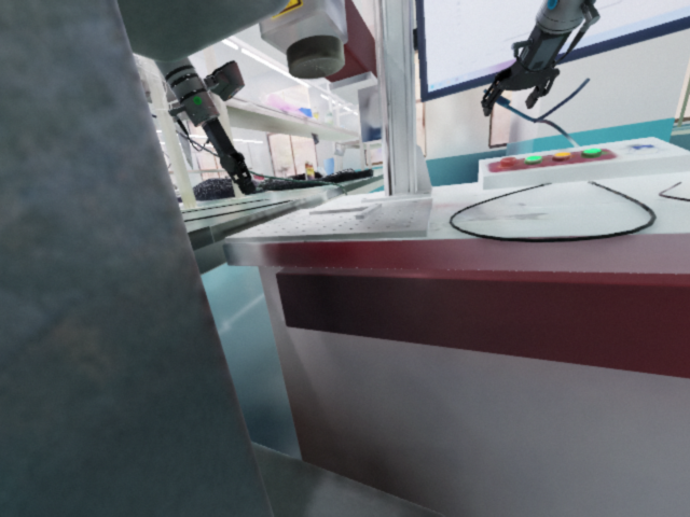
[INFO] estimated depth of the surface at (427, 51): 57.5 cm
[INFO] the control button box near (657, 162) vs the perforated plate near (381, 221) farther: The control button box
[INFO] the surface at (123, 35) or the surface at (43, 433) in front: The surface at (43, 433)
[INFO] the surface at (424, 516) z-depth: 42.3 cm
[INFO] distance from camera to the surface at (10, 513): 7.4 cm
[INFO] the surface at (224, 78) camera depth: 47.7 cm
